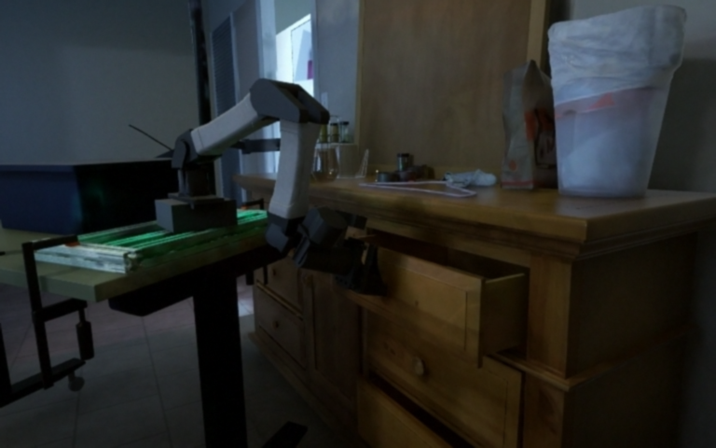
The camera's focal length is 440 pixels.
**Question:** Which is at less depth: the drawer at (287, 324) or point (298, 435)? Answer in a sentence.
**Answer:** Comparing how far the drawer at (287, 324) and point (298, 435) are from the camera, the nearer is point (298, 435).

**Question:** Which is at less depth: the white bin at (624, 87) or the light blue cloth at (476, 178)? Answer in a sentence.
**Answer:** Comparing how far the white bin at (624, 87) and the light blue cloth at (476, 178) are from the camera, the nearer is the white bin.

**Question:** Which is at less depth: point (70, 213) or point (449, 203)? Answer in a sentence.
**Answer:** Comparing how far point (70, 213) and point (449, 203) are from the camera, the nearer is point (449, 203).

**Question:** Which is at less depth: point (431, 121) or point (335, 21)? Answer in a sentence.
**Answer:** Comparing how far point (431, 121) and point (335, 21) are from the camera, the nearer is point (431, 121).

